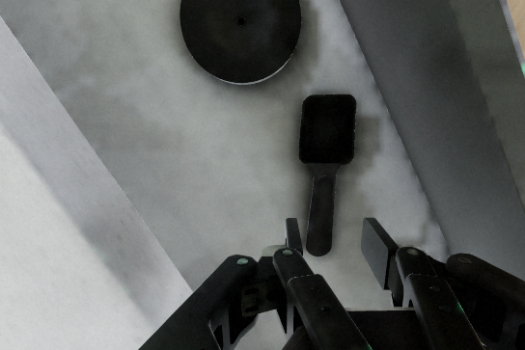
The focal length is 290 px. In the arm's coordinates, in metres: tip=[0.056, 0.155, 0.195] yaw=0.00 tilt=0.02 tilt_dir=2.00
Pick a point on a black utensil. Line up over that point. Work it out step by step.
Black utensil: at (319, 129)
Going straight down, the gripper lands at: (308, 184)
Offset right in the image ≈ 0.008 m
Offset up in the image ≈ 0.050 m
Image right, in the arm's axes = (cos(yaw), sin(yaw)) = (cos(0.00), sin(0.00)) = (1.000, 0.000)
Image up, in the arm's axes = (-sin(yaw), cos(yaw)) = (0.000, 1.000)
Move = offset right * image right + offset up * image up = 0.008 * (1.000, 0.000) + 0.050 * (0.000, 1.000) = (0.008, 0.050) m
Target = tip + move = (0.056, 0.155) + (0.008, 0.050) = (0.064, 0.205) m
Distance to move = sqrt(0.008^2 + 0.050^2) = 0.051 m
Lined up to begin with (within 0.02 m)? 0.051 >= 0.02, so no
